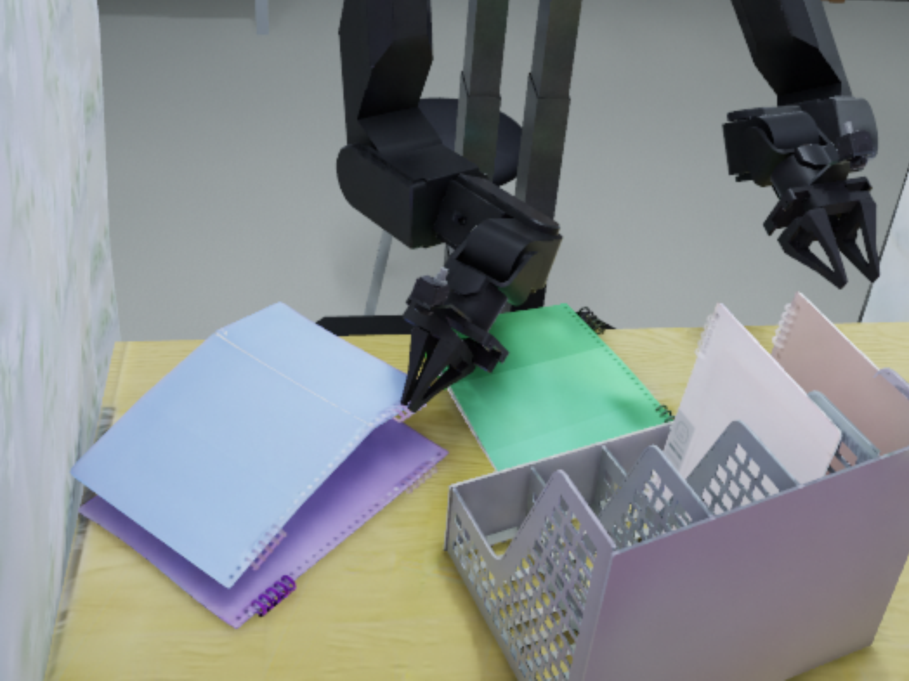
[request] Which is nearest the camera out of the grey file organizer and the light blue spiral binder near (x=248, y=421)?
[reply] the grey file organizer
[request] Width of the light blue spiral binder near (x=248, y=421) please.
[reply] 0.280 meters
